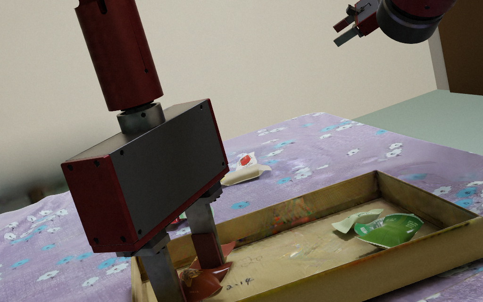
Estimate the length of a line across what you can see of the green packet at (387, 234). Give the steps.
True size ≈ 5.1 cm
Endpoints: (372, 245), (415, 216)
Size in pixels = √((415 - 372)² + (245 - 216)²) = 52 px
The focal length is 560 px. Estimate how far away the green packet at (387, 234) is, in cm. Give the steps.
Depth = focal length · true size / size in pixels = 560 · 5.1 / 52 = 54.9 cm
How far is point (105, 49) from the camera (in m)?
0.426
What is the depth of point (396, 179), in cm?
61.8
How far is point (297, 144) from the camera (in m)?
0.995
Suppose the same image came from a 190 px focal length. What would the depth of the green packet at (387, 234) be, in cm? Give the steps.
Depth = focal length · true size / size in pixels = 190 · 5.1 / 52 = 18.6 cm
